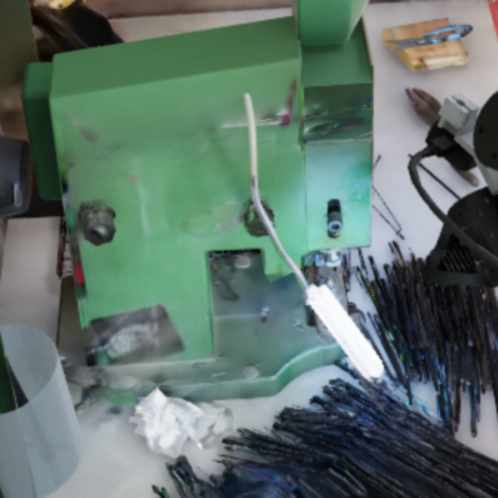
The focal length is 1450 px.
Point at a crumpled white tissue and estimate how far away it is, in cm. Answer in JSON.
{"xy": [178, 420], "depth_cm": 123.0}
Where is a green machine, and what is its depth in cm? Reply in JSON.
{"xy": [129, 178], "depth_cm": 111.9}
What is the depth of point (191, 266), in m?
1.188
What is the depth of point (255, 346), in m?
1.278
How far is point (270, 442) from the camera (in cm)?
121.4
